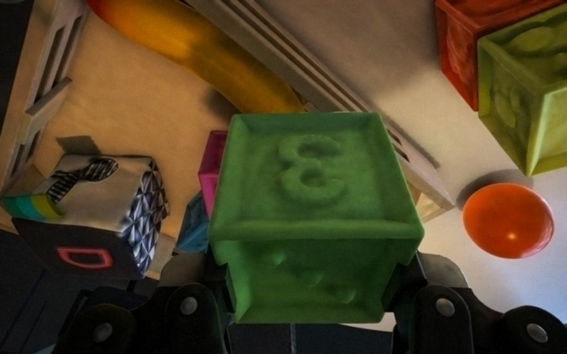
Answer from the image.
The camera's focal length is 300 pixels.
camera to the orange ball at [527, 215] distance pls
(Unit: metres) It's 0.257 metres away.
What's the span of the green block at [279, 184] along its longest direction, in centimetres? Maybe 7.5 centimetres.
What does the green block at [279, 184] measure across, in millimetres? I'd put it at 53 millimetres.
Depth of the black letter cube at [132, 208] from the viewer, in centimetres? Roughly 23.5 centimetres.
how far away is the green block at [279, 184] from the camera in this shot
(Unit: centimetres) 8.6 centimetres from the camera.
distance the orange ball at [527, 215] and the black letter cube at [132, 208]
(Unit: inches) 13.0 inches
